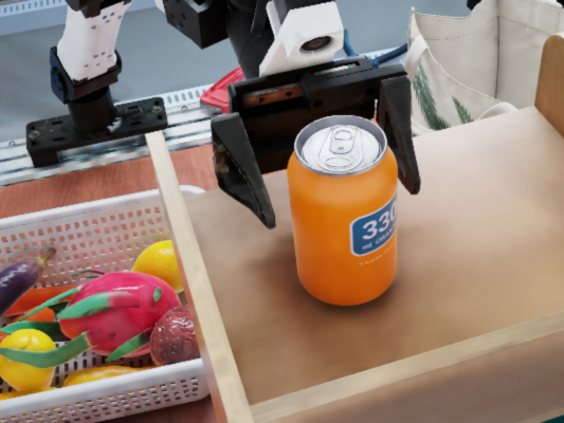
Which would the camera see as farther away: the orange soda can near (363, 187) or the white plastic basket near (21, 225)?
the white plastic basket
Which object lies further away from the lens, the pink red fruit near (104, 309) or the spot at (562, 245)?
the pink red fruit near (104, 309)
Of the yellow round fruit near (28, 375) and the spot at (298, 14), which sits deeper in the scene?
the yellow round fruit near (28, 375)
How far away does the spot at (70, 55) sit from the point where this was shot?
approximately 105.2 cm
